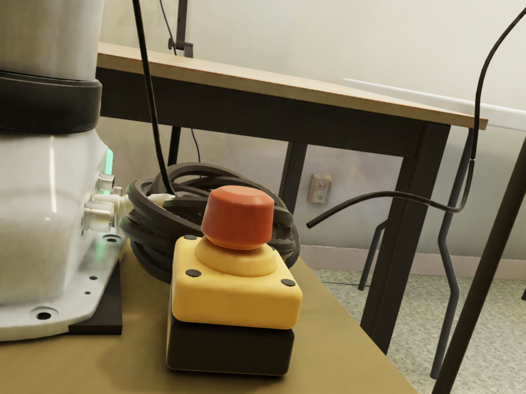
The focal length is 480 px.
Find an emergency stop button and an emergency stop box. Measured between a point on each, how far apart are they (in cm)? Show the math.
Emergency stop button: at (250, 211), depth ≈ 27.7 cm
Emergency stop box: at (205, 333), depth ≈ 27.1 cm
Gap across the image ≈ 7.4 cm
Depth gap = 27.7 - 27.1 = 0.6 cm
Straight-line distance = √(gap across the image² + depth gap²) = √(7.4² + 0.6²) = 7.4 cm
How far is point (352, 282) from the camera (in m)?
1.888
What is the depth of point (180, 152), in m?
1.689
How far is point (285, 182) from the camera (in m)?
1.427
